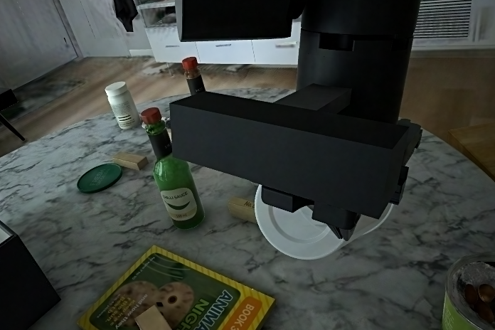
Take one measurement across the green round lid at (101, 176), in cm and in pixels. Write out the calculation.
Physical size: about 8.4 cm
Opposite edges: (78, 189), (121, 167)
Apparent size = sqrt((121 - 78)^2 + (189 - 167)^2) = 48 px
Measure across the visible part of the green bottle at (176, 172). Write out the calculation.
Physical size: about 4.7 cm
Opposite edges: (155, 180), (189, 169)
Apparent size = sqrt((189 - 155)^2 + (180 - 169)^2) = 36 px
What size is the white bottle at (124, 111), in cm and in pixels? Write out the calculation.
Physical size: about 8.0 cm
Opposite edges: (118, 94), (131, 127)
Apparent size = sqrt((131 - 118)^2 + (127 - 94)^2) = 35 px
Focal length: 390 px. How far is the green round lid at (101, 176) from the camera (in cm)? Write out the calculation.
Depth = focal length * physical size / apparent size = 390 * 8.4 / 48 = 68.2 cm
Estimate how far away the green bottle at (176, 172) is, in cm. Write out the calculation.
Depth = focal length * physical size / apparent size = 390 * 4.7 / 36 = 50.9 cm
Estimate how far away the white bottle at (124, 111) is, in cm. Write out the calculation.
Depth = focal length * physical size / apparent size = 390 * 8.0 / 35 = 89.1 cm
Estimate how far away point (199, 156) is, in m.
0.165
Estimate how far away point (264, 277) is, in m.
0.445
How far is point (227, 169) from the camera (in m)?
0.158
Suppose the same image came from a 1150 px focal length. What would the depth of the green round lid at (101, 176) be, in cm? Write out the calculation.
Depth = focal length * physical size / apparent size = 1150 * 8.4 / 48 = 201.2 cm
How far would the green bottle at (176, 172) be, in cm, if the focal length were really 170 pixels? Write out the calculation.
Depth = focal length * physical size / apparent size = 170 * 4.7 / 36 = 22.2 cm
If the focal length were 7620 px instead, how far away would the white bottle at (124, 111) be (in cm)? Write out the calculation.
Depth = focal length * physical size / apparent size = 7620 * 8.0 / 35 = 1741.7 cm
